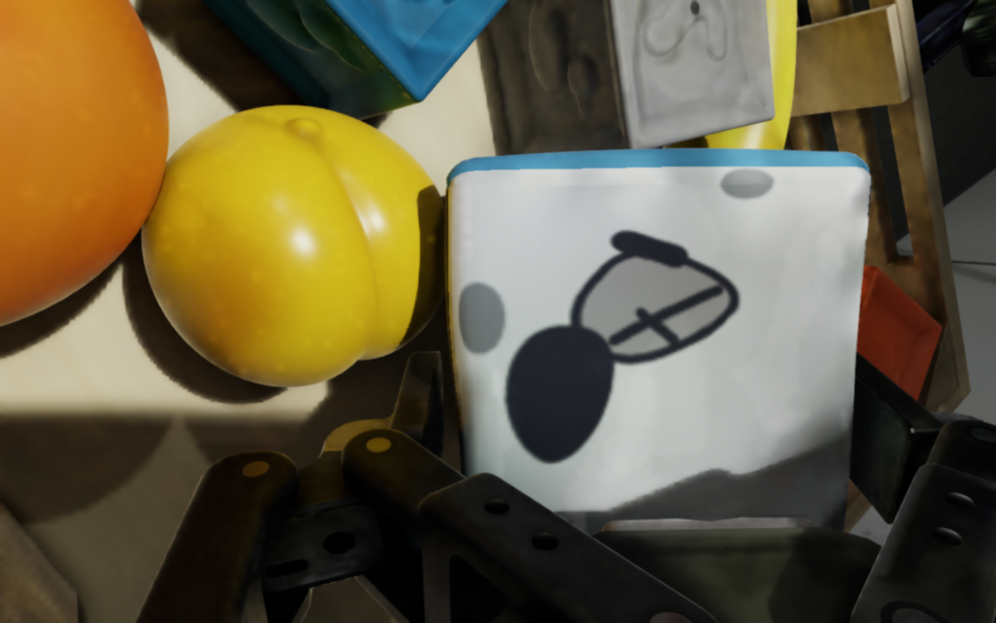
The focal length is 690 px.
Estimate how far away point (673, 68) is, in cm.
16.9
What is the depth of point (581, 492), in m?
0.132
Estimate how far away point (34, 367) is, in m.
0.148
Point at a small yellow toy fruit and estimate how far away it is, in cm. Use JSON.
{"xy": [289, 239], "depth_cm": 11.8}
